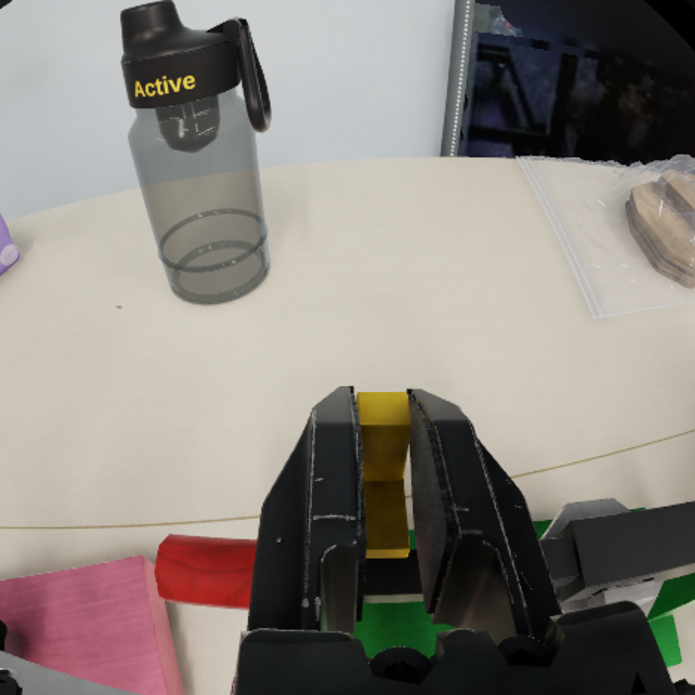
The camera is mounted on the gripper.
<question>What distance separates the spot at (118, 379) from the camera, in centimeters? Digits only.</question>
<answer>26.6</answer>
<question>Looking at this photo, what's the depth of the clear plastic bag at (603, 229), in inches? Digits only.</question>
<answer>14.5</answer>
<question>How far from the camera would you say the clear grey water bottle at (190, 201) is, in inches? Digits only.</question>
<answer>9.8</answer>
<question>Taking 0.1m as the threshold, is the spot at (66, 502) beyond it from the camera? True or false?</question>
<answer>True</answer>
